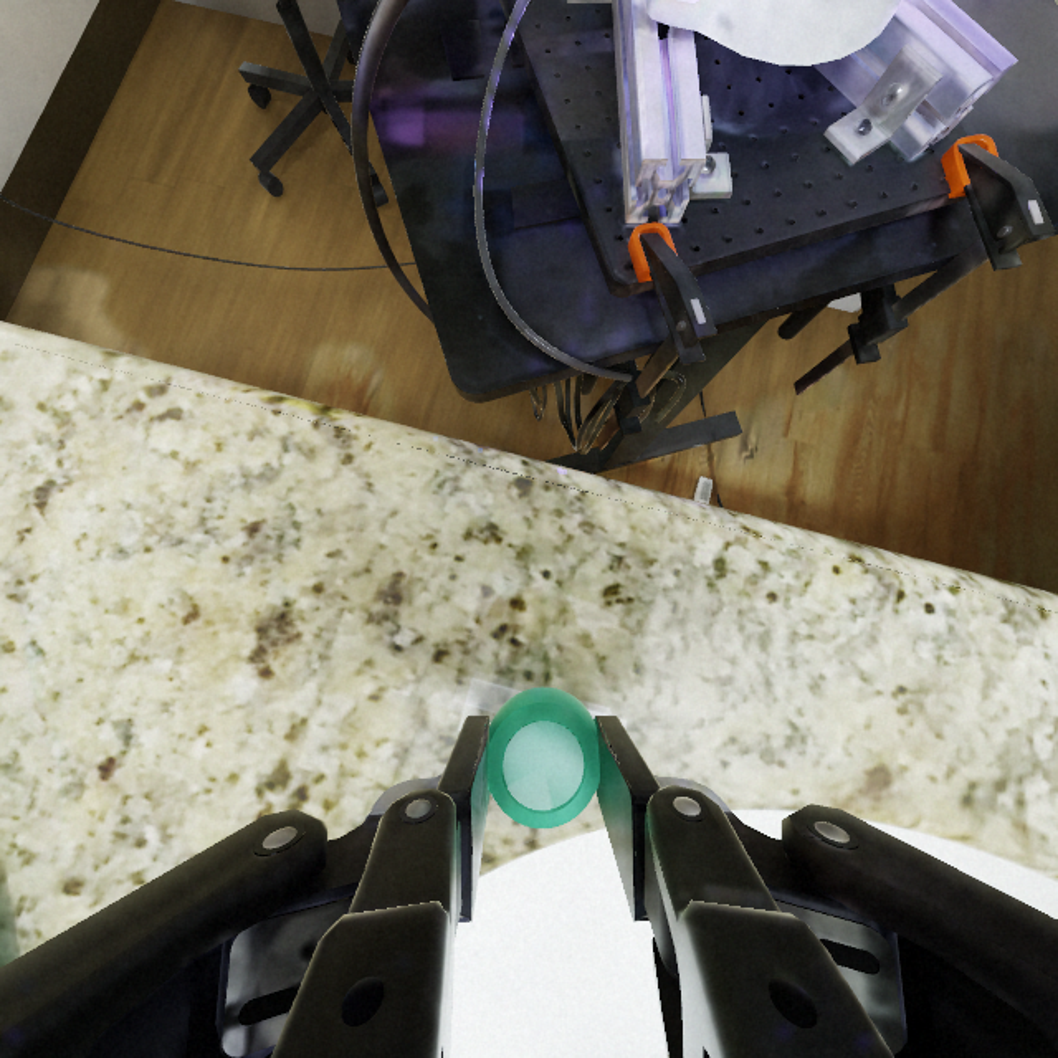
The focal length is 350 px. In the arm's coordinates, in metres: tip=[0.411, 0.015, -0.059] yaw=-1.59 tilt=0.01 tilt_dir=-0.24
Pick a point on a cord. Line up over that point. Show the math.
Cord: pixel (557, 354)
Spot straight below the gripper: (540, 716)
Error right in the image ≈ 0.018 m
Error up in the image ≈ 0.205 m
Image right, in the arm's axes = (cos(yaw), sin(yaw)) = (cos(-1.59), sin(-1.59)) = (-0.019, -1.000)
Image up, in the arm's axes = (-sin(yaw), cos(yaw)) = (1.000, -0.019)
Move = error right × image right + error up × image up = 0.018 × (-0.019, -1.000) + 0.205 × (1.000, -0.019) = (0.205, -0.022) m
Target = tip + move = (0.411, 0.015) + (0.205, -0.022) = (0.616, -0.007) m
Distance to move = √(0.205² + (-0.022)²) = 0.206 m
Lined up to begin with (within 0.02 m)? 0.206 ≥ 0.02, so no
